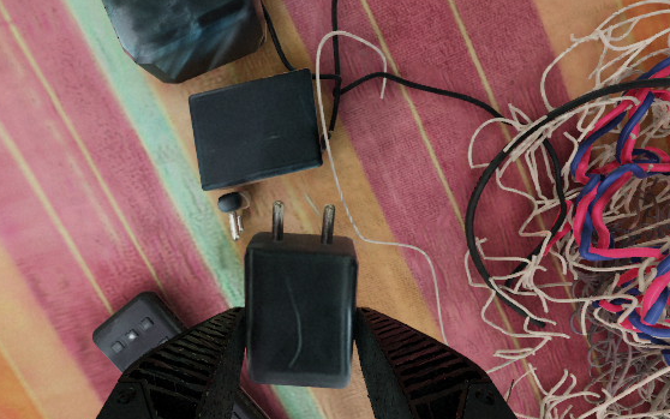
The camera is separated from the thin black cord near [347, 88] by 19.0 centimetres.
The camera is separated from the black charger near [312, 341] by 11.9 centimetres.
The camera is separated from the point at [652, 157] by 21.2 centimetres.
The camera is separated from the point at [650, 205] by 21.7 centimetres.
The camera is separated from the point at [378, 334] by 11.2 centimetres.
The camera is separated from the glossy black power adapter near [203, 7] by 14.2 centimetres.
